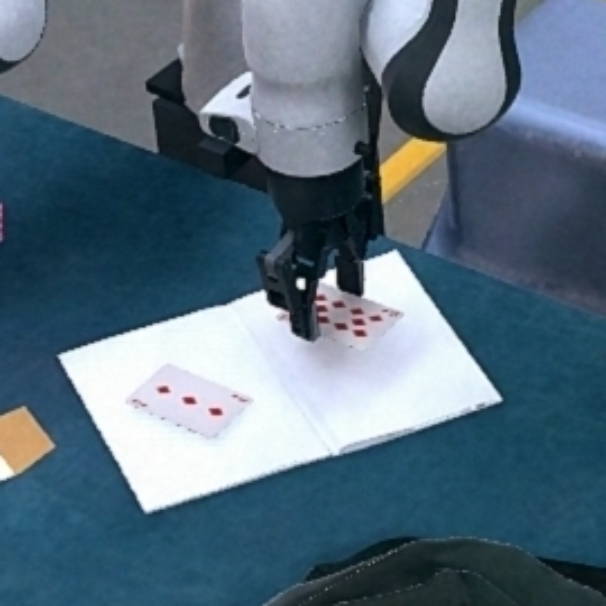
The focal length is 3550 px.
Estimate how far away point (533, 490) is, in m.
2.700
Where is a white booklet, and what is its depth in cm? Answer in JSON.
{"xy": [398, 393], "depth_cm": 280.5}
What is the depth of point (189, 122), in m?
3.168
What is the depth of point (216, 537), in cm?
270.9
